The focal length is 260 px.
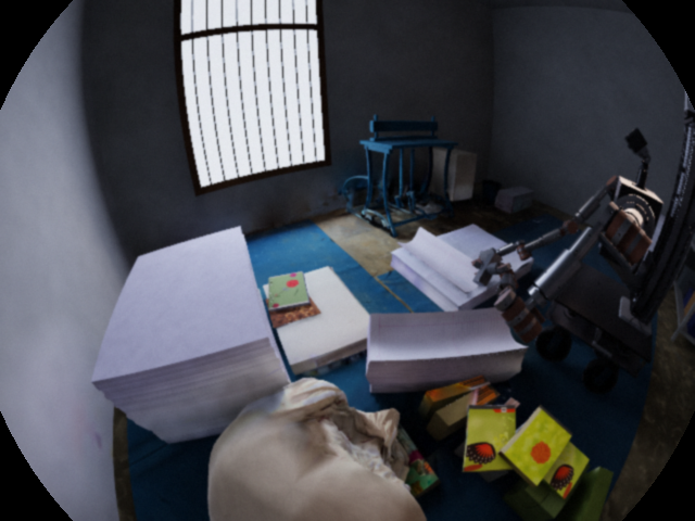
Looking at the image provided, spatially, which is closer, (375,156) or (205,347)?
(205,347)

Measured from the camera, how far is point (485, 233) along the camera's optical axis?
182.3 cm

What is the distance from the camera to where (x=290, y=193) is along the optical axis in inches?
86.18

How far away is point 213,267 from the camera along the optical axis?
90.9 centimetres

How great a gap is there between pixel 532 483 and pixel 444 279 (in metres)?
1.096

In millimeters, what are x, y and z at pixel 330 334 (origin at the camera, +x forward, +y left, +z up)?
(1120, 74, -329)

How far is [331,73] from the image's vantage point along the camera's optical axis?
71.47 inches

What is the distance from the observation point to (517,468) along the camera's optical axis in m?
0.448

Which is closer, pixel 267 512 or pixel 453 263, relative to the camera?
pixel 267 512

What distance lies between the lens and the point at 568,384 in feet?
2.596

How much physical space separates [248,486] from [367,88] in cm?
264.7

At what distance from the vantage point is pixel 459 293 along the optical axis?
49.77 inches

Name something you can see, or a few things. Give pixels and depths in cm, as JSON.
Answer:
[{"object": "yellow school notebook", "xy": [544, 433], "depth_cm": 50.7}]

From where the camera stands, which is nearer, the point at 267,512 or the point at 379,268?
the point at 267,512

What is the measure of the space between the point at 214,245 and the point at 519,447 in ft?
4.488

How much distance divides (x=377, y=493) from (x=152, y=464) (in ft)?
2.964

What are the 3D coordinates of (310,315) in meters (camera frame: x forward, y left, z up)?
(1.223, 0.180, -0.263)

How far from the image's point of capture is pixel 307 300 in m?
1.290
